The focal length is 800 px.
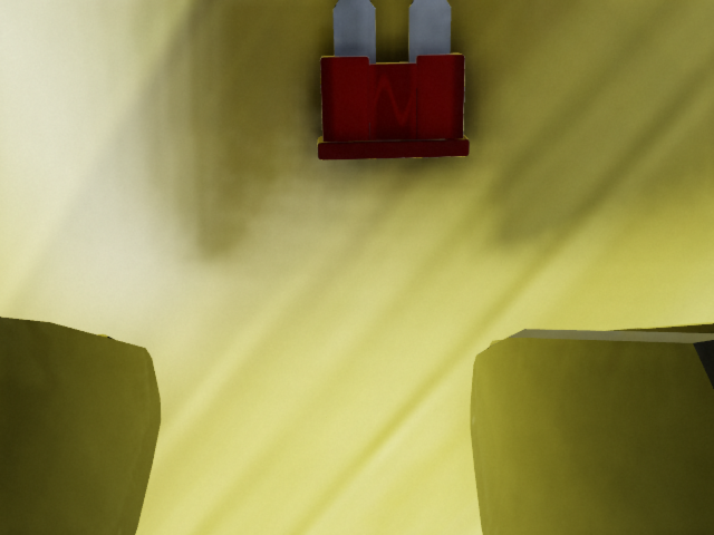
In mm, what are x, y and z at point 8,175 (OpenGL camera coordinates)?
(-46, 12, -107)

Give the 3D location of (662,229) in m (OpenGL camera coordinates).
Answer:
(0.043, 0.005, -0.114)

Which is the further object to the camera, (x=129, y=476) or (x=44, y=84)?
(x=44, y=84)

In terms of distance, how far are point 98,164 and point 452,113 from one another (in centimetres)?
4.7

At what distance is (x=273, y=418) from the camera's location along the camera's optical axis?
0.413 feet

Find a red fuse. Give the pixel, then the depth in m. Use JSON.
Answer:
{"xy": [413, 120], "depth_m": 0.102}

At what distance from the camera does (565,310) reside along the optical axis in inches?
4.70

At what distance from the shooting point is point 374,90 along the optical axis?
101 mm

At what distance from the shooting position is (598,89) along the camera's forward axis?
105 mm

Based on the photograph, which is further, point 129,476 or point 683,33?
point 683,33

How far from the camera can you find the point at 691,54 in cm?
10.3

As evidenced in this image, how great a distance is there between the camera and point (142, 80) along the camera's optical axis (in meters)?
0.102

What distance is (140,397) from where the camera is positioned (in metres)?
0.085

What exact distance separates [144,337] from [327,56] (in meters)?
0.049

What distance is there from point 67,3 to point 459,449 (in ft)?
0.284

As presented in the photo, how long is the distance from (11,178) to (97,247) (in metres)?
0.014

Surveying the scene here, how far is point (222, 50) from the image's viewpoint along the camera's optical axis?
0.101 m

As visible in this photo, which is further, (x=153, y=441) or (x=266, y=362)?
(x=266, y=362)
